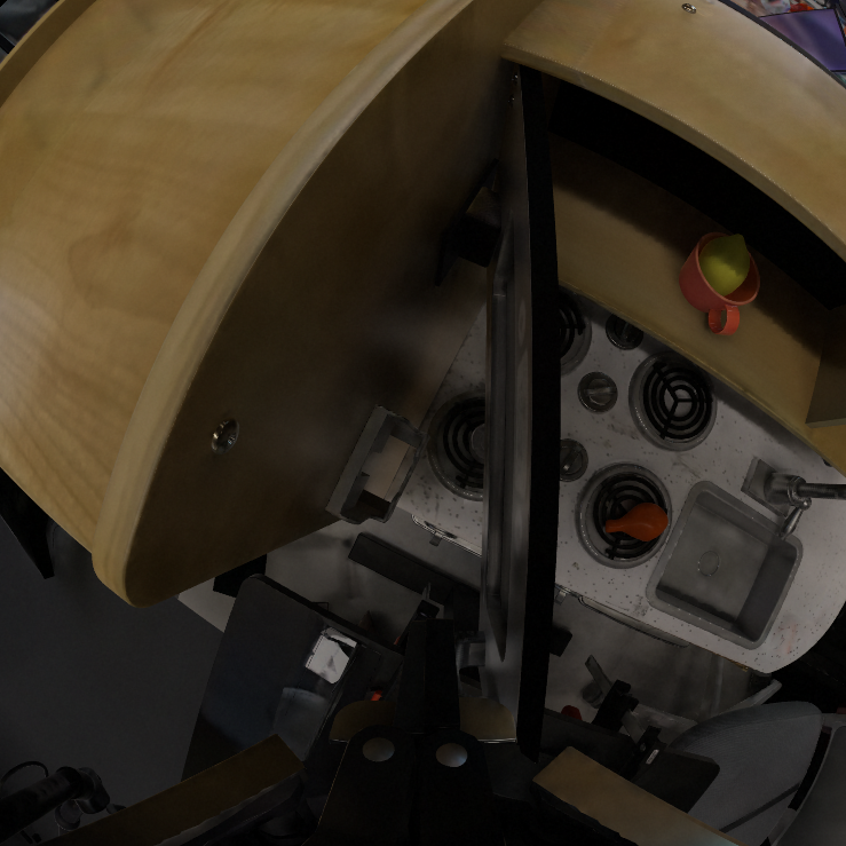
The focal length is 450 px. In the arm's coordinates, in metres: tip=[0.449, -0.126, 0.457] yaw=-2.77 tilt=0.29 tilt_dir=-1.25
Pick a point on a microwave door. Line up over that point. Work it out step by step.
Microwave door: at (512, 665)
Going straight down, the gripper lands at: (445, 509)
Gap right in the image ≈ 0.026 m
Gap up in the image ≈ -0.021 m
Image right, in the arm's axes = (cos(yaw), sin(yaw)) = (cos(-2.77), sin(-2.77)) = (-0.932, -0.363)
Image up, in the arm's axes = (-sin(yaw), cos(yaw)) = (0.363, -0.932)
Move = gap right × image right + gap up × image up = 0.026 × (-0.932, -0.363) + (-0.021) × (0.363, -0.932) = (-0.032, 0.010) m
Target = tip + move = (0.449, -0.126) + (-0.032, 0.010) = (0.417, -0.116) m
Length of the move = √((-0.032)² + 0.010²) = 0.034 m
Lined up already (within 0.02 m)? 0.034 ≥ 0.02, so no
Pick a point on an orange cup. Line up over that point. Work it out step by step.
Orange cup: at (694, 285)
Going straight down, the gripper lands at: (445, 509)
Gap right in the image ≈ 0.180 m
Gap up in the image ≈ 0.180 m
Image right, in the arm's axes = (cos(yaw), sin(yaw)) = (cos(-2.77), sin(-2.77)) = (-0.932, -0.363)
Image up, in the arm's axes = (-sin(yaw), cos(yaw)) = (0.363, -0.932)
Move = gap right × image right + gap up × image up = 0.180 × (-0.932, -0.363) + 0.180 × (0.363, -0.932) = (-0.102, -0.233) m
Target = tip + move = (0.449, -0.126) + (-0.102, -0.233) = (0.347, -0.359) m
Length of the move = √((-0.102)² + (-0.233)²) = 0.254 m
Lined up already (within 0.02 m)? 0.254 ≥ 0.02, so no
